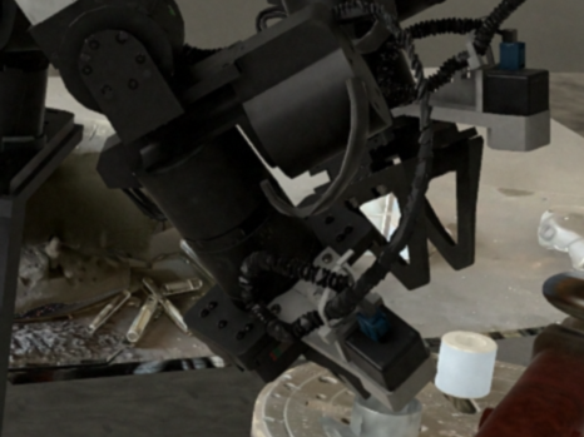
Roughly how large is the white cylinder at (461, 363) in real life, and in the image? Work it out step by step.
True size ≈ 3.4 cm
Endpoints: (438, 360), (493, 369)
Apparent size = √((493 − 438)² + (369 − 360)²) = 56 px
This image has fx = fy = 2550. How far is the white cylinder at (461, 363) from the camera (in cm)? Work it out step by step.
Depth = focal length × true size ÷ apparent size = 2550 × 3.4 ÷ 56 = 154.8 cm
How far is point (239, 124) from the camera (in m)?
1.277
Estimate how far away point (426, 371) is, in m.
1.307
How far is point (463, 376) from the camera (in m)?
1.562
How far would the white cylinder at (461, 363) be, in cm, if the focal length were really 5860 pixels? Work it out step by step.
Depth = focal length × true size ÷ apparent size = 5860 × 3.4 ÷ 56 = 355.8 cm
